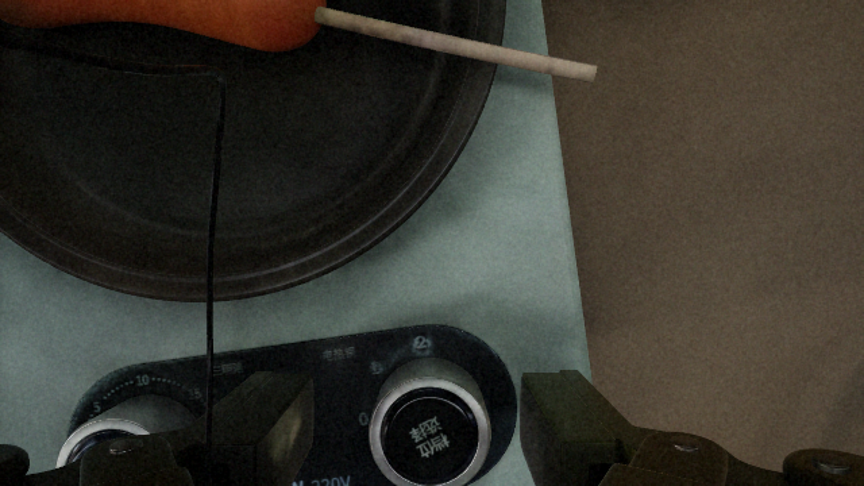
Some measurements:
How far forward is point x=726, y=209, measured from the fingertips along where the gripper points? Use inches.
2.7 in
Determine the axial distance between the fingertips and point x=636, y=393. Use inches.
2.7 in
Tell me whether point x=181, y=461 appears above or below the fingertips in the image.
below
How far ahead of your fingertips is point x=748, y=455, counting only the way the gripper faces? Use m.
0.067 m
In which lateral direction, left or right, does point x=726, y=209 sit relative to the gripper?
right
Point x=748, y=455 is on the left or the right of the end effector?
right
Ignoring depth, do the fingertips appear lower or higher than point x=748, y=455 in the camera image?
higher
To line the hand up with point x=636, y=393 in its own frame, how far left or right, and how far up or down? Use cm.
right by 8.6 cm, down by 1.9 cm
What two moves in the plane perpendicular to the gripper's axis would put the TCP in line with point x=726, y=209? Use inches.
right by 4.8 in, up by 2.1 in
